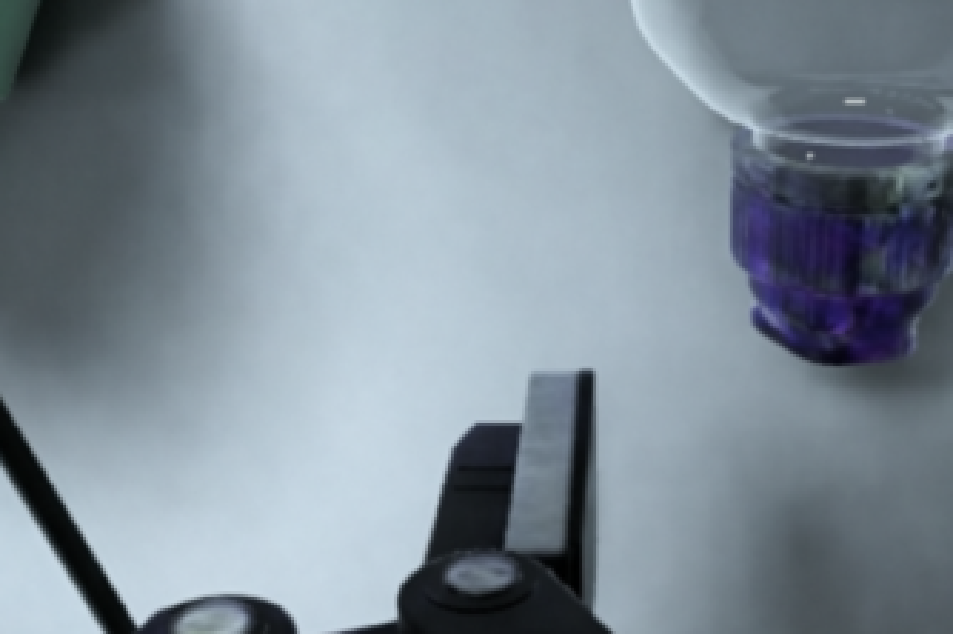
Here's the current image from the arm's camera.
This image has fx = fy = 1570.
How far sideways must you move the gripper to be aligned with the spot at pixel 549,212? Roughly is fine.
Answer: 2in to the left.
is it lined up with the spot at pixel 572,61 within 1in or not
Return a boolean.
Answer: False
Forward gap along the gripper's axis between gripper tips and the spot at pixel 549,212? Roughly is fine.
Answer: 4in.
